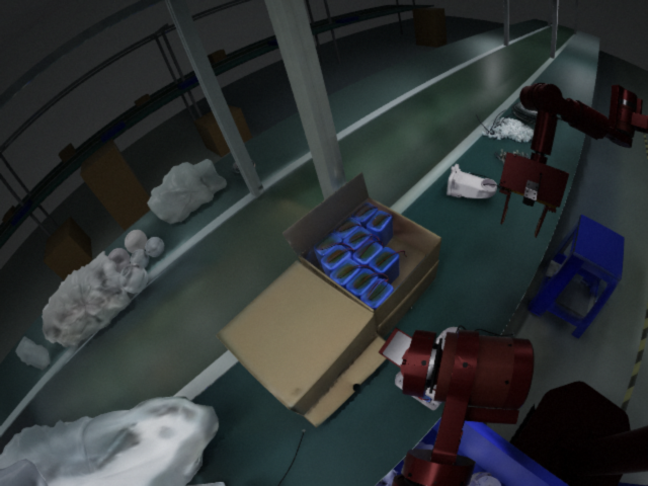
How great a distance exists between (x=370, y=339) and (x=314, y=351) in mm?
124

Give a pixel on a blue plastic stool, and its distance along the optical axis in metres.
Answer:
(590, 260), 0.828 metres

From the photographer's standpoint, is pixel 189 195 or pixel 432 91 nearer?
pixel 189 195

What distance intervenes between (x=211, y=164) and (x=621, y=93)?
1.35m

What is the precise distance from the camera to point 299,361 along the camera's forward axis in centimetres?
44.5

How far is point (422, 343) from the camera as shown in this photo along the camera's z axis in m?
0.21

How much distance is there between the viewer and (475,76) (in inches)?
55.57

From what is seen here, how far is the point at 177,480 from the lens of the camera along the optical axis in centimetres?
40.4

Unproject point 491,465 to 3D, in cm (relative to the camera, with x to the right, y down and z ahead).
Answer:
(44.2, 58.7, 52.6)

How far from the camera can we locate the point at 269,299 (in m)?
0.54

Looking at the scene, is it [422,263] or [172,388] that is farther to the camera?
[172,388]

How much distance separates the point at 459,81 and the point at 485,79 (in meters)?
0.19

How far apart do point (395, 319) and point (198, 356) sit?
48.2 cm

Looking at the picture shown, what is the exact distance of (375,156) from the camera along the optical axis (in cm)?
102.3

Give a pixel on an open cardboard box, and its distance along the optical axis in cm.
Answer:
(352, 192), 61.5 cm

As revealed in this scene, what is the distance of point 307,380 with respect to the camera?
42.2 centimetres

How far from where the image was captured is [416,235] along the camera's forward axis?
60.0cm

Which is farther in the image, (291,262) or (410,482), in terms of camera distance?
(291,262)

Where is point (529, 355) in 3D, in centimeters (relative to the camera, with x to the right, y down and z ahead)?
(15.1, 8.3, 16.8)
